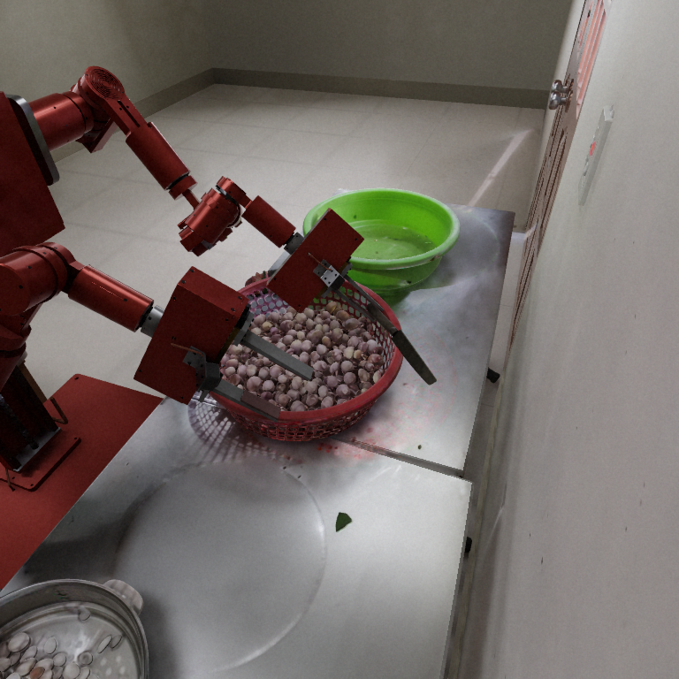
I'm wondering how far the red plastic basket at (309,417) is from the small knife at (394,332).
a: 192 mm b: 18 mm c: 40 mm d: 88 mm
a

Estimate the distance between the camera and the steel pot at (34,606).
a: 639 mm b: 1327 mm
a

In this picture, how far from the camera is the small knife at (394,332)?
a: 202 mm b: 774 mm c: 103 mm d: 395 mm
b

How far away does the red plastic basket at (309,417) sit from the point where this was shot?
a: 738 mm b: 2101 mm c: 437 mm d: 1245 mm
a

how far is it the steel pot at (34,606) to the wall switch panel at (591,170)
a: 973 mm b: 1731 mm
a

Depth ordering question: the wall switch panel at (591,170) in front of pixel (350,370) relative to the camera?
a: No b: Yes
b

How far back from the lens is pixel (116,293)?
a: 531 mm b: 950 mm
a

